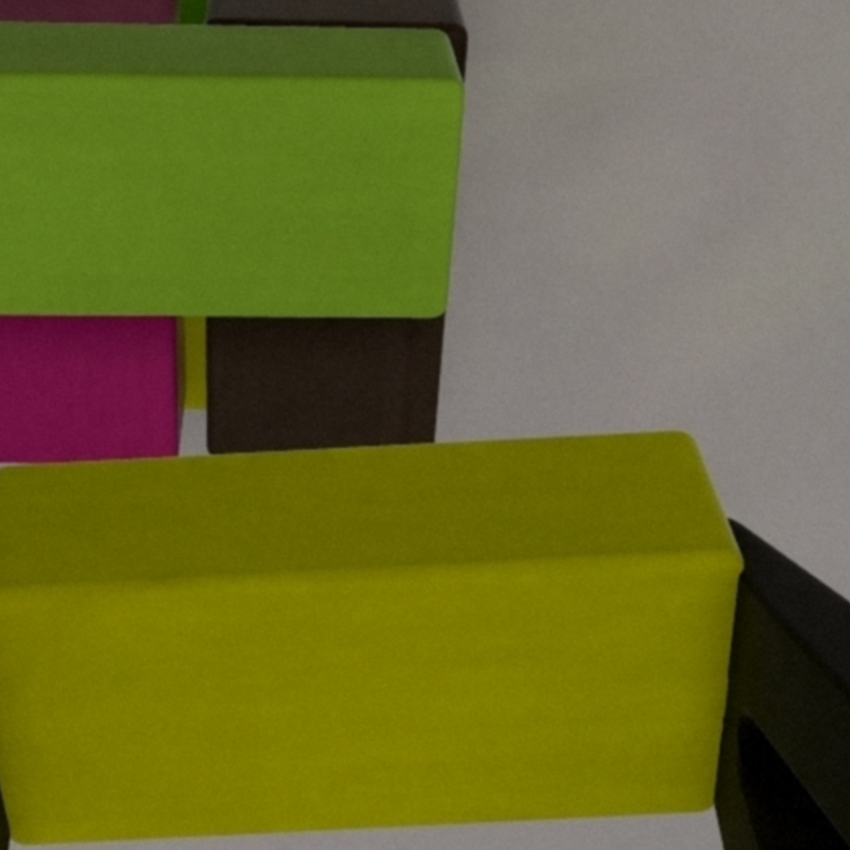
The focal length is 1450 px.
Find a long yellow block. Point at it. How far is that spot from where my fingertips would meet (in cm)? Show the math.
Where the fingertips would meet: pixel (349, 598), depth ≈ 11.6 cm
Long yellow block: pixel (219, 632), depth ≈ 10.1 cm
Forward = object depth - fingertip depth = 10.1 - 11.6 = -1.5 cm
Right of the fingertips ≈ -0.9 cm
Down from the fingertips ≈ -0.1 cm
Total distance = √(forward² + right² + down²) = √((-1.5)² + (-0.9)² + (-0.1)²) = 1.8 cm
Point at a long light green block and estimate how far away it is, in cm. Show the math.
Position in the image: (139, 225)
Edge pixels: (173, 315), (177, 24)
Size in pixels = √((177 - 173)² + (315 - 24)²) = 291 px
True size ≈ 3.0 cm
Distance = focal length × true size / size in pixels = 1450 × 3.0 / 291 = 14.9 cm
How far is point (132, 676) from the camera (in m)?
0.10
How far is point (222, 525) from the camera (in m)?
0.10
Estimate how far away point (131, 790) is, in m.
0.11
